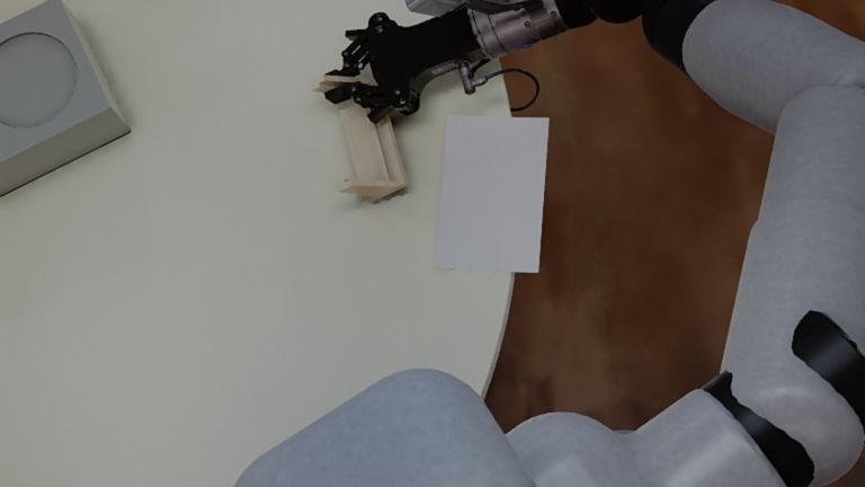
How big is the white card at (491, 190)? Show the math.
Real span ≈ 13.9 cm
Endpoints: (486, 270), (497, 117)
Span in pixels = √((497 - 486)² + (270 - 117)²) = 153 px
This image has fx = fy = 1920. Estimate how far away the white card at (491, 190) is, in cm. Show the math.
Distance from the camera = focal length · real span / span in pixels = 1920 · 13.9 / 153 = 174.4 cm
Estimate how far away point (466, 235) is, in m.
1.66
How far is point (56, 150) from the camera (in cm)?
168.9
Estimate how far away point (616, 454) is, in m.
1.09
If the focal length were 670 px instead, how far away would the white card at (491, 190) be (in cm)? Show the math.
Distance from the camera = focal length · real span / span in pixels = 670 · 13.9 / 153 = 60.9 cm
